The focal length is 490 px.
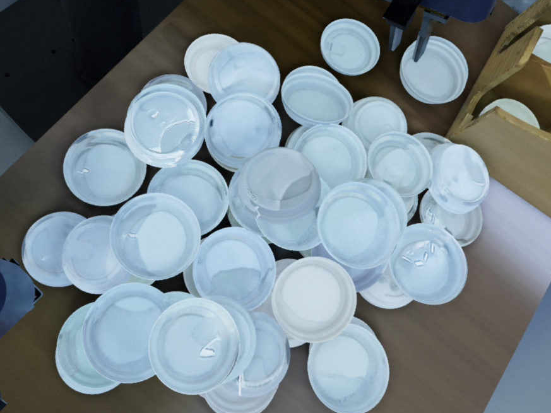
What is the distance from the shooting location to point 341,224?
52.0cm

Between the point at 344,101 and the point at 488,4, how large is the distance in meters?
0.19

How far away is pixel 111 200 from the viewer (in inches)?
21.52

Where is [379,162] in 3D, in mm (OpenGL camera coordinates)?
(124, 54, -592)

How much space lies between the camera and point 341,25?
651 mm

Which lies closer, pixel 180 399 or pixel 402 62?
pixel 180 399

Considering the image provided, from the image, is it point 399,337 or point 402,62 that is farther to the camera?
point 402,62

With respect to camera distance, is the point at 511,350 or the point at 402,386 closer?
the point at 402,386

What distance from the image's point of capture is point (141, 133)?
1.697ft

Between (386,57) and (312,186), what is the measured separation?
27.2 centimetres

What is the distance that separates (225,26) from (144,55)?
0.372 ft

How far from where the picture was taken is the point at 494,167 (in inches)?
25.13

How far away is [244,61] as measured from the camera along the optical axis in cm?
56.7

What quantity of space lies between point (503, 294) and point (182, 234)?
0.41 m

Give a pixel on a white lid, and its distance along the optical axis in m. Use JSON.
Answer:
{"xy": [438, 71], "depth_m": 0.651}

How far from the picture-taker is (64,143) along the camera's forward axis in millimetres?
548

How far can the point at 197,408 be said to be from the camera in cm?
52.7

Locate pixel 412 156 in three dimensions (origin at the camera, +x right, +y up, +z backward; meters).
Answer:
(0.167, 0.062, -0.606)
